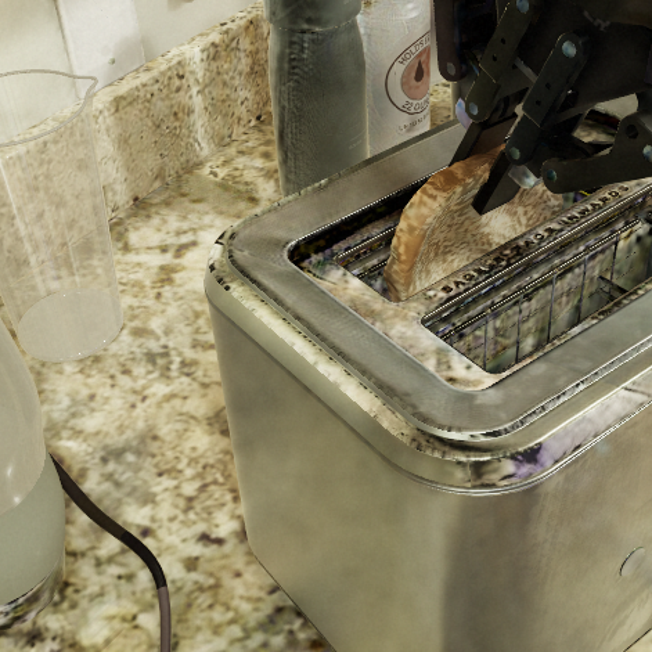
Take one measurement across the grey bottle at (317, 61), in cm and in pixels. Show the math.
Actual span ≈ 7.1 cm
Endpoints: (268, 66), (365, 58)
Span in pixels = sqrt((365 - 268)^2 + (66 - 58)^2) = 97 px
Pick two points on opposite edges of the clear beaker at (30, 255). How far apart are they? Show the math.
Actual span ≈ 19.2 cm
Endpoints: (11, 72), (42, 359)
Span in pixels = sqrt((42 - 11)^2 + (359 - 72)^2) = 289 px
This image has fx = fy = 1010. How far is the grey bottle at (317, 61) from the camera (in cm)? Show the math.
Depth = focal length * actual span / span in pixels = 1010 * 7.1 / 97 = 73.9 cm
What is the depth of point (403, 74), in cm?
78.5
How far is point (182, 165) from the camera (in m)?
0.856
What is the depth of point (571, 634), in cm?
40.9
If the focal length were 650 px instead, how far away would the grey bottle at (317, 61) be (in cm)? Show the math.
Depth = focal length * actual span / span in pixels = 650 * 7.1 / 97 = 47.6 cm
